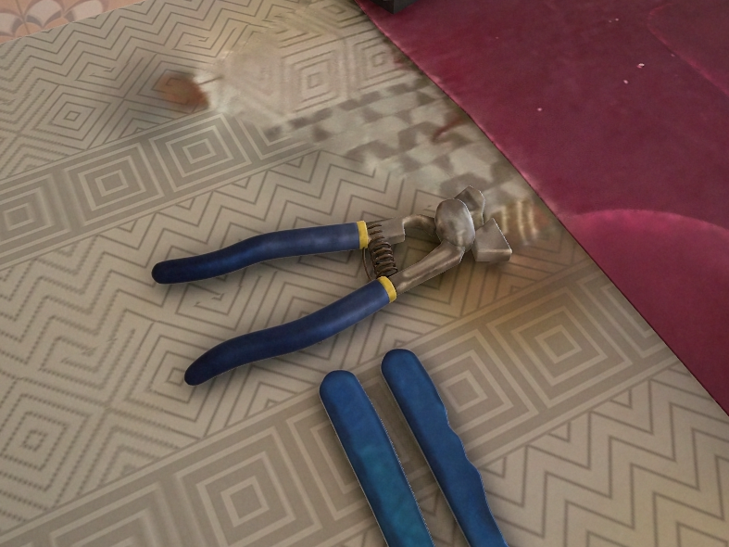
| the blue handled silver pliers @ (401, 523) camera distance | 297 mm |
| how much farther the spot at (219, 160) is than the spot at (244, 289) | 57 mm |
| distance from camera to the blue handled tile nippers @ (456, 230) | 378 mm |
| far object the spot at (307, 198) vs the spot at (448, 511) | the spot at (307, 198) |
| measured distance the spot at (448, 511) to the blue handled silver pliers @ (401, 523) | 25 mm |
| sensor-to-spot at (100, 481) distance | 312 mm |
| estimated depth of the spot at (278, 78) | 479 mm |
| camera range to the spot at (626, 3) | 532 mm |
